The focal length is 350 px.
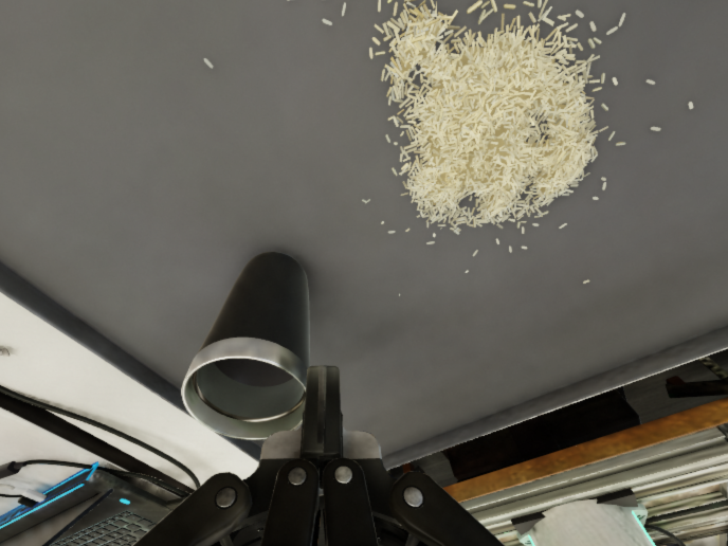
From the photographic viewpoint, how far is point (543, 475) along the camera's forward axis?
1.817ft

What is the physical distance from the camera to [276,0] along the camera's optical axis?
22.0cm

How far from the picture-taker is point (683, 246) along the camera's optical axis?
0.336 m

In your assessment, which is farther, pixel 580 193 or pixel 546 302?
pixel 546 302

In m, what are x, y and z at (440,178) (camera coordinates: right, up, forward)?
(0.053, 0.067, 0.277)

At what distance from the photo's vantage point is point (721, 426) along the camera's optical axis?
50.5 centimetres

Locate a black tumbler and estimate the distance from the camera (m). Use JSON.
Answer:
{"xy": [254, 401], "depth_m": 0.223}

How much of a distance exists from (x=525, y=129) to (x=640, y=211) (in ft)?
0.433

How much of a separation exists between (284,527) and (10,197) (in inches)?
13.16

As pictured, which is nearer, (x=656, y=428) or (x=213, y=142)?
(x=213, y=142)

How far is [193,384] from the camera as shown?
0.191 meters

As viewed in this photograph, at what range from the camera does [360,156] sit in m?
0.268

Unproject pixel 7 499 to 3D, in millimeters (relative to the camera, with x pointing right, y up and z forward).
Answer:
(-543, -345, 432)

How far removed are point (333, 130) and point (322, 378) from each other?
0.635ft

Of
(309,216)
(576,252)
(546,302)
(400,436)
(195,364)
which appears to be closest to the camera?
(195,364)

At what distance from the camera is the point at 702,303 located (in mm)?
372

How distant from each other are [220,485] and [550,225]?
0.312m

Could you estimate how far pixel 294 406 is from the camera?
21.0cm
